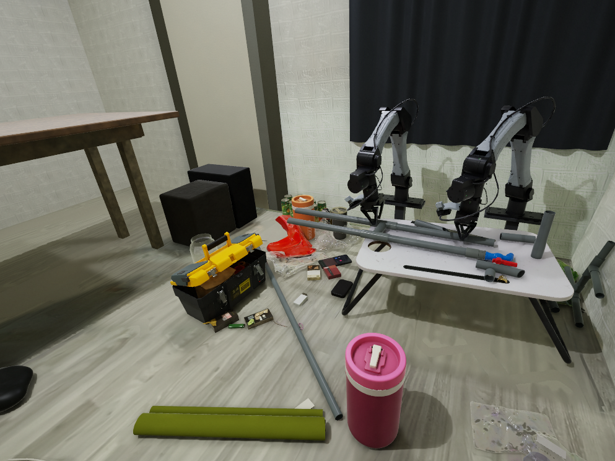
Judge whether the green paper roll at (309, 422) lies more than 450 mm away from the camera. yes
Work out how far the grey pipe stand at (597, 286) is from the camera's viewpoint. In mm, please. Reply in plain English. The grey pipe stand at (597, 286) sits 966 mm from the camera.
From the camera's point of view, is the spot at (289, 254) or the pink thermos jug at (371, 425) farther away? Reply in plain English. Between the pink thermos jug at (371, 425) and the spot at (289, 254), the one lying at greater depth is the spot at (289, 254).
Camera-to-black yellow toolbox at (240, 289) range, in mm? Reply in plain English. The distance from the camera to the black yellow toolbox at (240, 289) is 1229 mm.
